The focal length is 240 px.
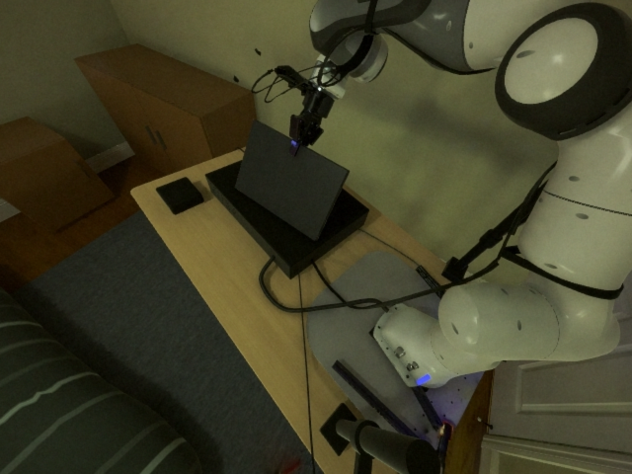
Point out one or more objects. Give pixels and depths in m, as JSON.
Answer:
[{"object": "laptop", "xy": [319, 177], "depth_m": 0.658}]

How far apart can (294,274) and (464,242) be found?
1337 millimetres

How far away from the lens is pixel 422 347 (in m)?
0.523

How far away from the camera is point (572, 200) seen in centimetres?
23.9

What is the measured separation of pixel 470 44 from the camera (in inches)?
12.01

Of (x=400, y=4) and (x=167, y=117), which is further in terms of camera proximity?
(x=167, y=117)

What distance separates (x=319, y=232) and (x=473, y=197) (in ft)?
3.572

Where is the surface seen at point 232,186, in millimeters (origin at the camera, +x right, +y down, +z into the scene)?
(-276, -175, 840)

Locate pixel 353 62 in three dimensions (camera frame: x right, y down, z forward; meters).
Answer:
(0.083, -0.360, 0.483)

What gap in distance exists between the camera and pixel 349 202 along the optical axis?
832 mm

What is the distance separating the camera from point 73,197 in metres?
1.815

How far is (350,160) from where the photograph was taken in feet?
5.203

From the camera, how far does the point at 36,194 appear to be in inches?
64.73

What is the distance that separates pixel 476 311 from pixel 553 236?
0.128 meters

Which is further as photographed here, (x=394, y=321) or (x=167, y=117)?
(x=167, y=117)

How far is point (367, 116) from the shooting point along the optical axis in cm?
131.1

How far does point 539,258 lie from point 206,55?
2.116 m

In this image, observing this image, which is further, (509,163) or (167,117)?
(167,117)
